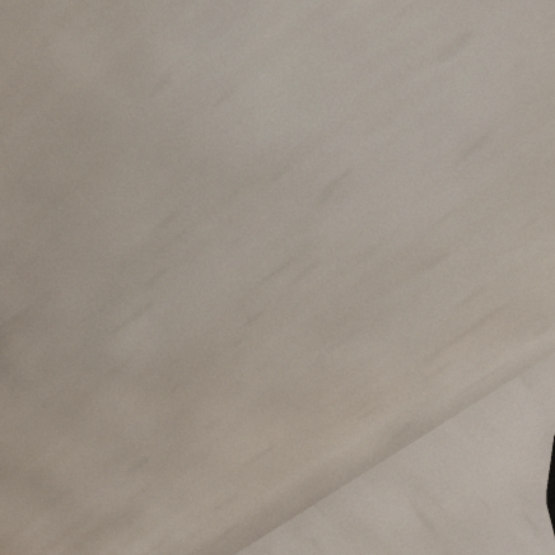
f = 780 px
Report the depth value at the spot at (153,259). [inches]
Roughly 7.3 inches.
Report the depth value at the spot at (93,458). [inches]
Roughly 8.0 inches.
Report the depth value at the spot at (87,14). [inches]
Roughly 6.5 inches.
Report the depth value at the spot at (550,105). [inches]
Roughly 6.8 inches.
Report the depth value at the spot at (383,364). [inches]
Roughly 7.7 inches.
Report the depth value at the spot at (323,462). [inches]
Roughly 8.1 inches.
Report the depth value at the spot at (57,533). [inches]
Roughly 8.4 inches.
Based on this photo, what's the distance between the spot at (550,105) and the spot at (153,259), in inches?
Roughly 3.8 inches.
